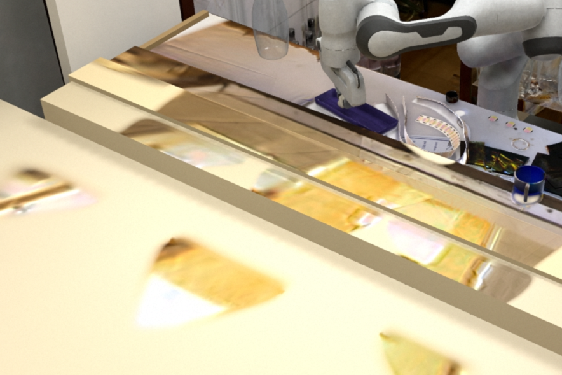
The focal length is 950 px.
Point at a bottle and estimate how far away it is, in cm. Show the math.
Location: (276, 35)
Opposite edges: (252, 9), (286, 7)
Size in pixels = sqrt((286 - 252)**2 + (9 - 7)**2) = 34 px
Real size ~ 8.7 cm
Depth = focal length * real size / size in pixels = 950 * 8.7 / 34 = 243.1 cm
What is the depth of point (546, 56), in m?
2.155
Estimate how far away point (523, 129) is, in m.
2.171
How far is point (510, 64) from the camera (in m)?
2.532
